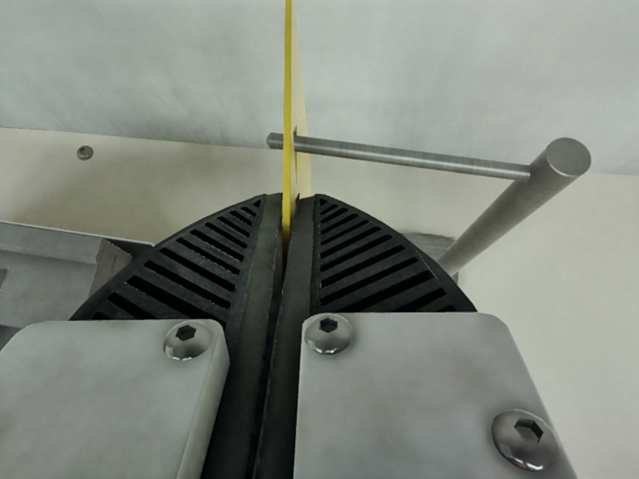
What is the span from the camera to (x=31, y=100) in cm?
32.2

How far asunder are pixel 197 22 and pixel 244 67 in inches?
1.54

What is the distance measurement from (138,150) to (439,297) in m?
0.339

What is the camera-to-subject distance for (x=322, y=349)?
58mm

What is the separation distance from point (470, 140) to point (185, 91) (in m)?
0.210

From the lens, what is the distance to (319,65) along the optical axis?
25.1 centimetres

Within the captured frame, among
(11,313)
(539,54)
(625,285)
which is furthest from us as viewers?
(625,285)

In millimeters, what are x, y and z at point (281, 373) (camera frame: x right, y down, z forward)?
(-6, 21, 65)

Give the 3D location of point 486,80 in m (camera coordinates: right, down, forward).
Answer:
(0.100, -0.096, 0.250)

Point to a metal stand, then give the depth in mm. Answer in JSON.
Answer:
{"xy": [570, 162], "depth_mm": 112}

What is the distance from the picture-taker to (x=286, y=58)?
0.118 m

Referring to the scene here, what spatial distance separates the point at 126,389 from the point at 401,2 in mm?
212

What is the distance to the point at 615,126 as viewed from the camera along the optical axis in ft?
0.924

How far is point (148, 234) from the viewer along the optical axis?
334 millimetres

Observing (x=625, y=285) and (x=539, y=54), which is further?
(x=625, y=285)

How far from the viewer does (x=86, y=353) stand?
0.060m

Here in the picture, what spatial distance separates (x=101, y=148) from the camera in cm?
35.9

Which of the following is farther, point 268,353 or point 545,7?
point 545,7
